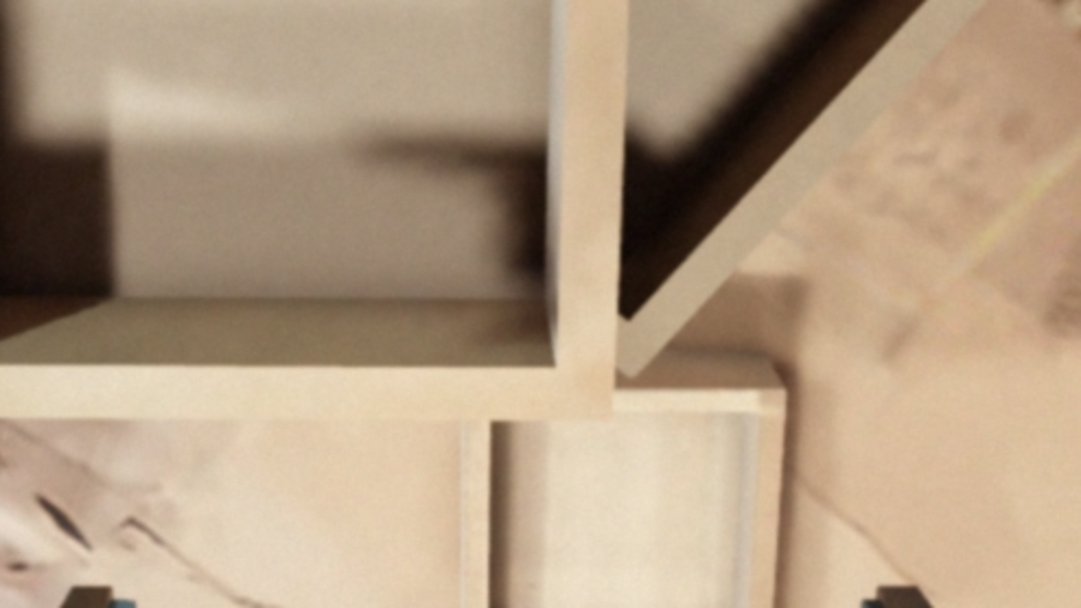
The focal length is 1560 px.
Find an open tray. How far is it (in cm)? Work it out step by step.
Pixel: (657, 536)
Edges: (462, 559), (774, 559)
Size in pixels = 774 - 462 = 312 px
Physical size ~ 12.8 cm
Depth = focal length * physical size / size in pixels = 1560 * 12.8 / 312 = 64.0 cm
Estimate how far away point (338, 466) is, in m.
0.678
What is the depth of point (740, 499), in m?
0.665
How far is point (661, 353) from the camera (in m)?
0.659
